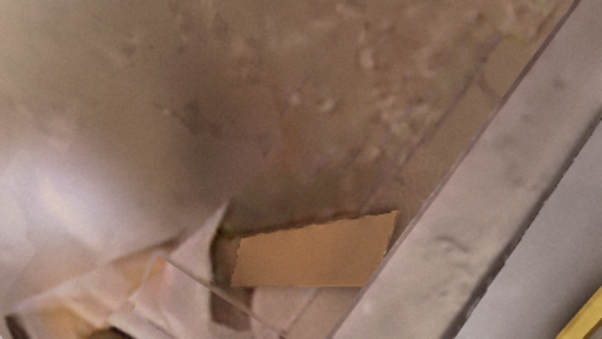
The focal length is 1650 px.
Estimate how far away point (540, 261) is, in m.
0.654
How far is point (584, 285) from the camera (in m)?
0.648
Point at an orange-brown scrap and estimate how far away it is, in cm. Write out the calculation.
Pixel: (342, 246)
Edge pixels: (311, 224), (321, 285)
Size in pixels = sqrt((321 - 311)^2 + (285 - 224)^2) = 62 px
Actual size ≈ 4.6 cm
Depth = focal length * actual size / size in pixels = 1650 * 4.6 / 62 = 122.4 cm
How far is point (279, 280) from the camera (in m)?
1.234
